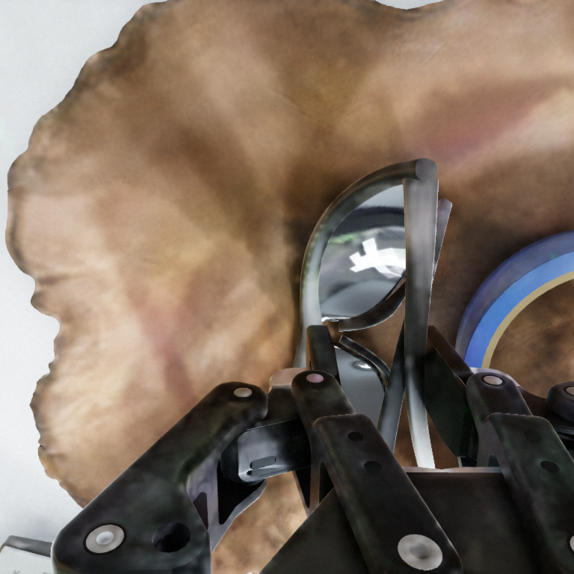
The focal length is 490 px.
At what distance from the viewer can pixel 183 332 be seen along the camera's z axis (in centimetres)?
17.3

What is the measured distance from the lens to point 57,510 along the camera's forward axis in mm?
234

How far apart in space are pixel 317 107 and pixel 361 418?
97 millimetres

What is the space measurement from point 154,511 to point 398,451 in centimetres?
14.1

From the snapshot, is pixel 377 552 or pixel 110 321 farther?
pixel 110 321

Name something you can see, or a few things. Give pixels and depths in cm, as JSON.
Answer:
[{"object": "blue tape roll", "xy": [480, 316], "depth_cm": 17.2}, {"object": "sunglasses", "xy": [399, 239], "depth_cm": 17.5}]

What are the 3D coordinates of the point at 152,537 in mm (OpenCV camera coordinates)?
(-21, 39, 76)

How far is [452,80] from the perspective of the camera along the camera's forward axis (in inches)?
5.75

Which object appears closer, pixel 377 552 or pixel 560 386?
pixel 377 552

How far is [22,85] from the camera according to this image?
17.6cm

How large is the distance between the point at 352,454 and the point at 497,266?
128 mm

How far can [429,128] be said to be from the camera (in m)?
0.158

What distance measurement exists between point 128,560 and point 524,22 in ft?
0.506

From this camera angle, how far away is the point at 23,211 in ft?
0.461

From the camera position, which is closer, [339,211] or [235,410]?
[235,410]

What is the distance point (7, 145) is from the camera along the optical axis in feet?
0.598

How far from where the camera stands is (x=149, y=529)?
7.7 cm

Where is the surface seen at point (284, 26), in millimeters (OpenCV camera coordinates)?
(-1, -70, 133)
